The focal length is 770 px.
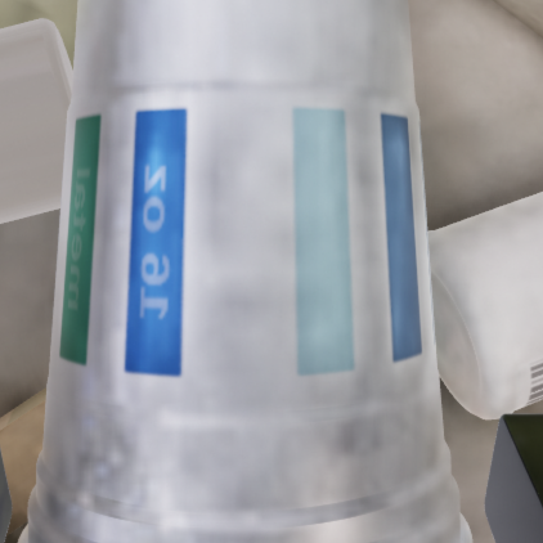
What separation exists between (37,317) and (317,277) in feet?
0.37

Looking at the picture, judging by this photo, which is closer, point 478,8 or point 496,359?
point 496,359

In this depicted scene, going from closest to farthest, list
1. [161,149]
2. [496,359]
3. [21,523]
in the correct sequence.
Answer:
[161,149]
[496,359]
[21,523]

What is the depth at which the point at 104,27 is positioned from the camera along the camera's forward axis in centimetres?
13.9

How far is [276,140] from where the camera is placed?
0.13 m

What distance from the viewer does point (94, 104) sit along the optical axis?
0.458 feet

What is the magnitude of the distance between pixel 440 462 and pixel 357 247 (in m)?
0.05

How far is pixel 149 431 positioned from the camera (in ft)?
0.43

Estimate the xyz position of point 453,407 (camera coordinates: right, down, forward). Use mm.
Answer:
(57, 42, 244)

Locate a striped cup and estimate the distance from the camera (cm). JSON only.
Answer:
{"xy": [279, 449], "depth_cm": 12.9}

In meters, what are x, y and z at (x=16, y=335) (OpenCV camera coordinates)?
(-0.071, 0.018, 0.215)

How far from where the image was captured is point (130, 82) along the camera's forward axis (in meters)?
0.14

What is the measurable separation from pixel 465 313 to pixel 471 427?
2.80 inches

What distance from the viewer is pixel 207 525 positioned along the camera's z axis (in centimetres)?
12.7

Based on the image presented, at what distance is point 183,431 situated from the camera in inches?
5.08

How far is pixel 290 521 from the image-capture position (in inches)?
5.07

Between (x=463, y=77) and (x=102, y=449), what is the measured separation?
6.08 inches
